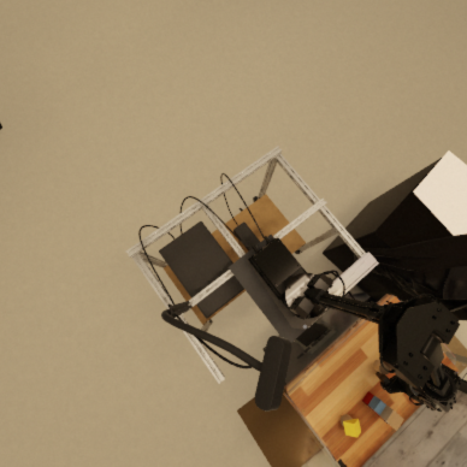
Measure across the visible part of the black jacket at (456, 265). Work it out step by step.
Physical span ~ 21.2 cm
Endpoints: (452, 236), (463, 307)
Span in the image = sqrt((463 - 452)**2 + (307 - 236)**2) = 72 px
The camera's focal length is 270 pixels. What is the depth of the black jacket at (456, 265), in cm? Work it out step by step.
Distance from the camera = focal length * physical span / span in the image = 270 * 21.2 / 72 = 79.5 cm
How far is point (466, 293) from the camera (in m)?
0.77
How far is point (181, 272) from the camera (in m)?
0.80
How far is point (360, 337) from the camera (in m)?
0.72
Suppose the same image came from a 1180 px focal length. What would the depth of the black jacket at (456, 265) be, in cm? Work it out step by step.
Distance from the camera = focal length * physical span / span in the image = 1180 * 21.2 / 72 = 347.4 cm
